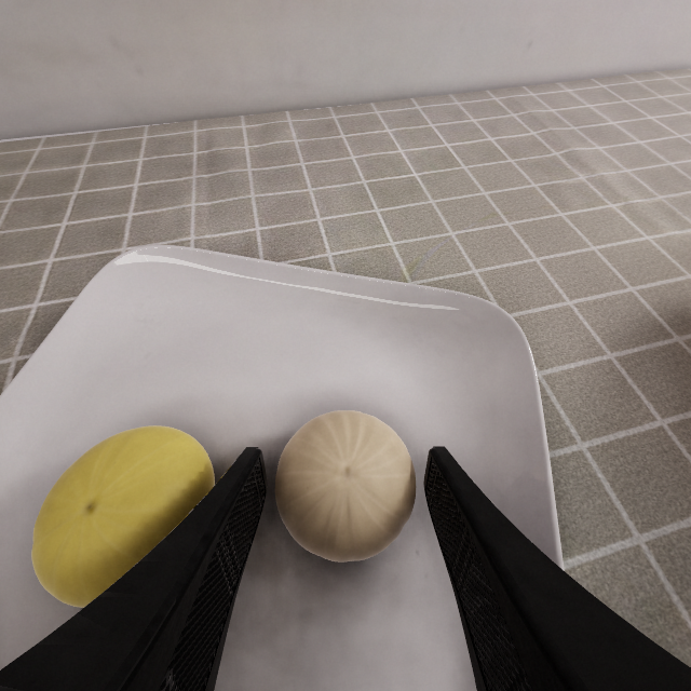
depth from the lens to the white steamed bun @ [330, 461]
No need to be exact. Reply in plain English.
The z-distance from the camera to the white steamed bun @ [330, 461] is 9 cm.
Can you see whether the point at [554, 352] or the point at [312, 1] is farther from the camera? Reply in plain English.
For the point at [554, 352] versus the point at [312, 1], the deeper object is the point at [312, 1].
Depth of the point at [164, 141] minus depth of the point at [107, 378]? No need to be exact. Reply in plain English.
The extra depth of the point at [164, 141] over the point at [107, 378] is 12 cm.
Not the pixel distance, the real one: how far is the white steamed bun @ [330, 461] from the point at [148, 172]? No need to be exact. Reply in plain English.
The vector from the white steamed bun @ [330, 461] to the point at [148, 172] has a length of 30 cm.
